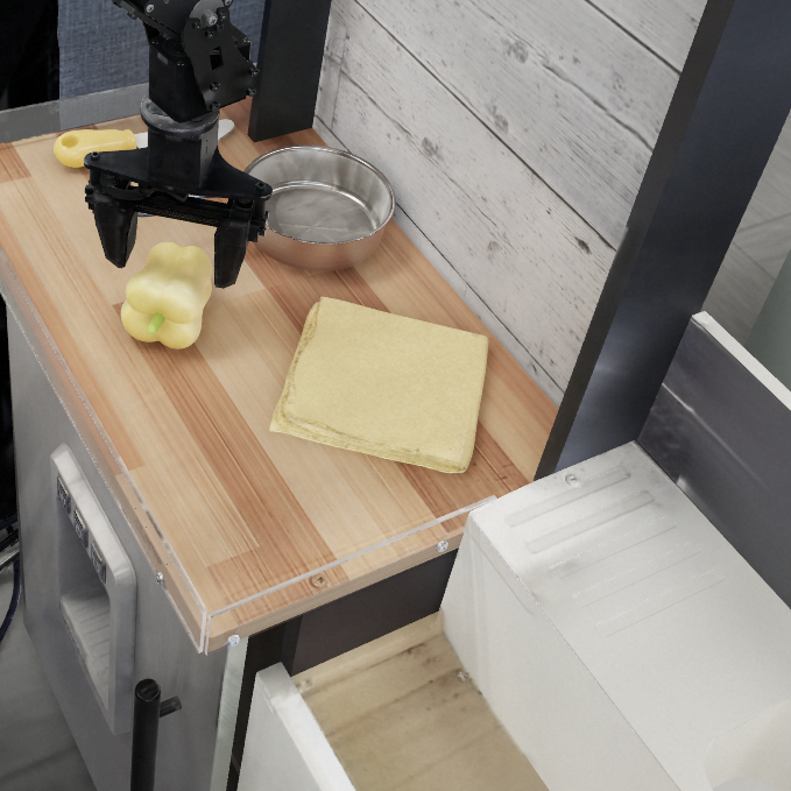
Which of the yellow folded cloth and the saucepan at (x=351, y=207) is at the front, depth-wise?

yellow folded cloth

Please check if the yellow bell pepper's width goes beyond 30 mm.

Yes.

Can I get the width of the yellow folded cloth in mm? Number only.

109

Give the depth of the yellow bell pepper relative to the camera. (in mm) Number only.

704

